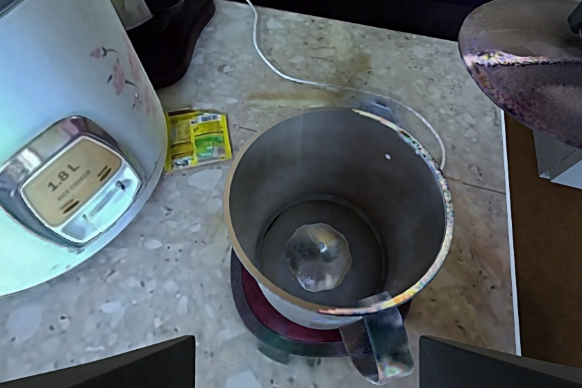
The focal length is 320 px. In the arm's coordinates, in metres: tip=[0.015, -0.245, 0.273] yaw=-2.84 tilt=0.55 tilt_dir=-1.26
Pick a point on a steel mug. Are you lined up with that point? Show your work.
Steel mug: at (346, 165)
Spot straight below the gripper: (294, 361)
Offset right in the picture ≈ 0.042 m
Offset up in the picture ≈ 0.131 m
Picture right, in the arm's axes = (cos(yaw), sin(yaw)) = (cos(-2.84), sin(-2.84)) = (-0.955, -0.297)
Picture up, in the arm's axes = (-sin(yaw), cos(yaw)) = (0.297, -0.955)
Move = offset right · picture right + offset up · picture up = 0.042 · (-0.955, -0.297) + 0.131 · (0.297, -0.955) = (-0.001, -0.138) m
Target = tip + move = (0.015, -0.245) + (-0.001, -0.138) = (0.014, -0.383) m
Distance to move = √((-0.001)² + (-0.138)²) = 0.138 m
Lined up (within 0.02 m)? 0.138 ≥ 0.02, so no
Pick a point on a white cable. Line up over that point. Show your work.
White cable: at (321, 83)
Spot straight below the gripper: (294, 361)
Offset right in the picture ≈ 0.036 m
Offset up in the picture ≈ 0.283 m
Picture right, in the arm's axes = (cos(yaw), sin(yaw)) = (cos(-2.84), sin(-2.84)) = (-0.955, -0.297)
Picture up, in the arm's axes = (-sin(yaw), cos(yaw)) = (0.297, -0.955)
Move = offset right · picture right + offset up · picture up = 0.036 · (-0.955, -0.297) + 0.283 · (0.297, -0.955) = (0.050, -0.281) m
Target = tip + move = (0.015, -0.245) + (0.050, -0.281) = (0.065, -0.526) m
Distance to move = √(0.050² + (-0.281)²) = 0.285 m
Lined up to begin with (within 0.02 m)? 0.285 ≥ 0.02, so no
